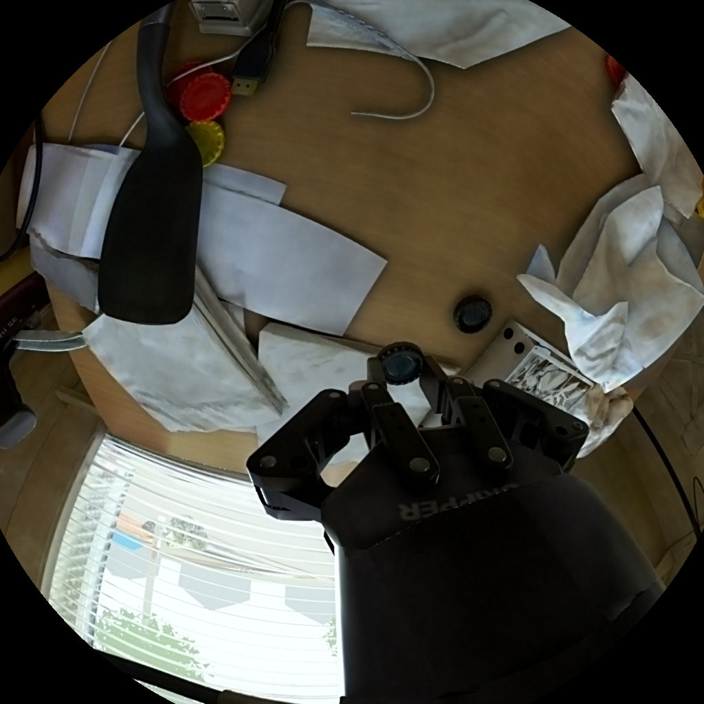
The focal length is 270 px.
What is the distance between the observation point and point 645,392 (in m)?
0.672

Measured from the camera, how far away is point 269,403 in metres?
0.219

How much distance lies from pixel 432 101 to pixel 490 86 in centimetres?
4.3

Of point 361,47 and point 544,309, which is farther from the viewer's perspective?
point 544,309

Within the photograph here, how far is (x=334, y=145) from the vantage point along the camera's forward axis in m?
0.122

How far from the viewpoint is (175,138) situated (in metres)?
0.098

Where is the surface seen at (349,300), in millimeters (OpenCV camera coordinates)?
(-2, -35, 182)

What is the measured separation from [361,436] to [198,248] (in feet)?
0.709

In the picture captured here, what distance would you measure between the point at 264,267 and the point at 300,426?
0.112 metres

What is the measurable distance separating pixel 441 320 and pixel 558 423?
12.7cm

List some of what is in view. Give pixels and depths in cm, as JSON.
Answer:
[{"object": "black spatula", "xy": [165, 245], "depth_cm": 12.0}, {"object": "black disc", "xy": [408, 357], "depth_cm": 16.3}, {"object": "crumpled white sheet", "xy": [647, 300], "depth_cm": 13.3}, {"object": "openwork rectangular holder", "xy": [513, 355], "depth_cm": 18.5}]

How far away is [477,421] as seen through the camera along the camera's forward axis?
8.8 centimetres

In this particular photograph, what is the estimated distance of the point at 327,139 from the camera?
11.9 cm

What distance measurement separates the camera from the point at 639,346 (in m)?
0.147

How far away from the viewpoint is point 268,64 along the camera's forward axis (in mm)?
79

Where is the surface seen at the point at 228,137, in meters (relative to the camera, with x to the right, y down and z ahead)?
(-0.072, -0.125, 0.112)
